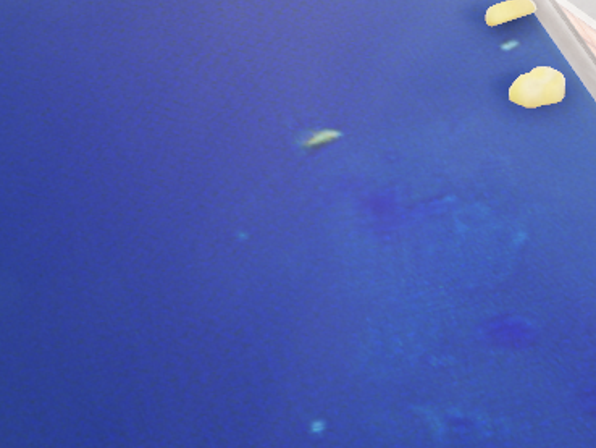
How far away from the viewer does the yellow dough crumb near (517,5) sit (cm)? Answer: Close to 69.2cm.
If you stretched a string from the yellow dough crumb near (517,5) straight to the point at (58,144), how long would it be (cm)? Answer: About 13.2cm apart.
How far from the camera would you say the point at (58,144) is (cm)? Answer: Maybe 64.4cm.
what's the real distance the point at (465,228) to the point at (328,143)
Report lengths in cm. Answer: Somewhere around 4.5cm.
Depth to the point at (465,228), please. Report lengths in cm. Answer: Close to 63.0cm.
